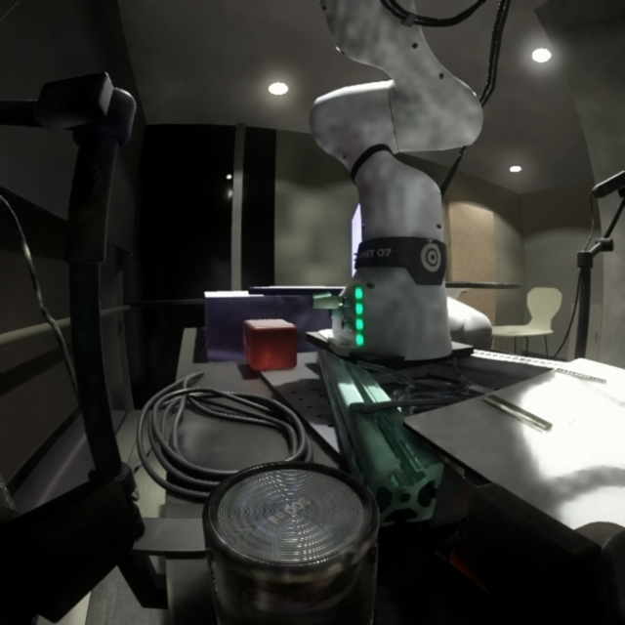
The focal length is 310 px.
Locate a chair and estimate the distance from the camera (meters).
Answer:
[504, 334], 1.647 meters

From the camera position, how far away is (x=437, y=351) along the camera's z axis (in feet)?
1.101

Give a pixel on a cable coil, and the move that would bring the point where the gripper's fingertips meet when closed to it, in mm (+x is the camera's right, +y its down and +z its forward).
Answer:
(283, 421), offset (-23, 52, 211)

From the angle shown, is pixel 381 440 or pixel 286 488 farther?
pixel 381 440

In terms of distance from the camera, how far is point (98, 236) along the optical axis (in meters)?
0.106

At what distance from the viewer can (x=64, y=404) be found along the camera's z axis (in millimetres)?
1078

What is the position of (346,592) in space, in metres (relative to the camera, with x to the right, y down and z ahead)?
(0.009, 0.079, 0.060)

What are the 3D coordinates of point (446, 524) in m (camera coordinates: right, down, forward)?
(0.081, 0.128, 0.141)

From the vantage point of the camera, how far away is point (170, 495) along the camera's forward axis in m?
0.167

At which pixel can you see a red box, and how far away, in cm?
(261,344), 45.2 cm

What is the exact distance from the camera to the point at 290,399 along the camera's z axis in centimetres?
33.7

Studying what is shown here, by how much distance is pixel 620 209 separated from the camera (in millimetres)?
414

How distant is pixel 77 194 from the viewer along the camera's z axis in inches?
3.82

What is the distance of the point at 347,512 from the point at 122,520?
66mm

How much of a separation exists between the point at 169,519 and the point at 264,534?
113mm

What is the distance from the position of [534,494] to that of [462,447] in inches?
1.92

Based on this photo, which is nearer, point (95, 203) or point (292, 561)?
point (292, 561)

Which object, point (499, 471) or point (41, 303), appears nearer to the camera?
point (499, 471)

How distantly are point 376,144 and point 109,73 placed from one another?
5.689 ft

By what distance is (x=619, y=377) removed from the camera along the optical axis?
0.196m
